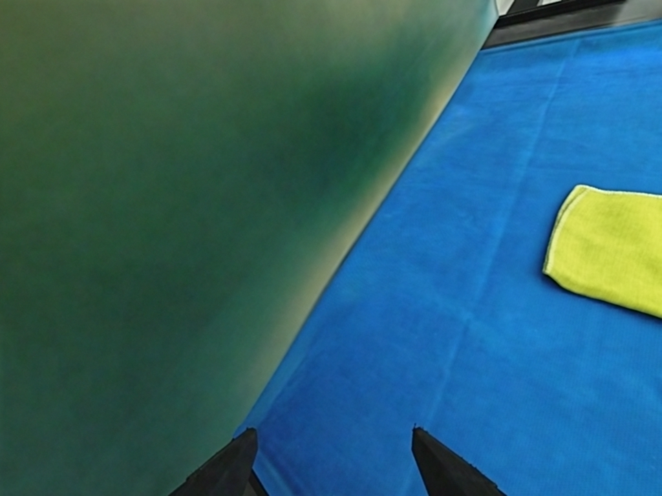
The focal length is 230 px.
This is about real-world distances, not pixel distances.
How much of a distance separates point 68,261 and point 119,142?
0.084m

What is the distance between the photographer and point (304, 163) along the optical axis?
26.7cm

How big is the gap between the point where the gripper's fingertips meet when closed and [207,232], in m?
0.185

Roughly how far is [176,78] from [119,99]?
39 mm

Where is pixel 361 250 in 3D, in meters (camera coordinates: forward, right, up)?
(0.372, 0.050, -0.004)

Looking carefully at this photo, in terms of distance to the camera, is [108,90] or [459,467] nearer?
[459,467]

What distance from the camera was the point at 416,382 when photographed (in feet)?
0.818

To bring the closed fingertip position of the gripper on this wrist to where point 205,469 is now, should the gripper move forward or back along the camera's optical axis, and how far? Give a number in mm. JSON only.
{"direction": "back", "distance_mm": 21}

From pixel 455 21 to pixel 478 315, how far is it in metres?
0.562

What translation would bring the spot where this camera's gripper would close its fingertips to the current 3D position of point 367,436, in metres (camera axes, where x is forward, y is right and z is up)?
(0.145, 0.037, -0.121)

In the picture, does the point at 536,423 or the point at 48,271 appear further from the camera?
the point at 536,423

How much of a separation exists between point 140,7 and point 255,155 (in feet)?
0.353

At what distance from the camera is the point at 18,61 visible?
0.366 feet

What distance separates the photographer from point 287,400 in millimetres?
289

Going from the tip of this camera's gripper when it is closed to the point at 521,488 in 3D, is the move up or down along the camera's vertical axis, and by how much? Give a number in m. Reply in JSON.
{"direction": "down", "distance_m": 0.118}

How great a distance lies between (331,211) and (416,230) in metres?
0.138

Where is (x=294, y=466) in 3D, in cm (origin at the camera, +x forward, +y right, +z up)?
(24.0, -3.9, -23.3)

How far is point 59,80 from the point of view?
0.400 ft

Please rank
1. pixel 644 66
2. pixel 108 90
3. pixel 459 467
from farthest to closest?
pixel 644 66 → pixel 108 90 → pixel 459 467

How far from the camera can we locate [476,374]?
9.21 inches

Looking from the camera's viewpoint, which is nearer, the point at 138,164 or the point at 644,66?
the point at 138,164

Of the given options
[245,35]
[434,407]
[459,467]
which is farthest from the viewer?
[434,407]

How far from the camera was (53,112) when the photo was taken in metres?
0.124

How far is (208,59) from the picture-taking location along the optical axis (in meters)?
0.168

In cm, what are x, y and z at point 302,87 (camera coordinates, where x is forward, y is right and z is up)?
(23.6, -3.0, 16.8)

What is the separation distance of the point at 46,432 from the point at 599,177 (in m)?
0.614

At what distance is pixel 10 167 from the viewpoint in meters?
0.119
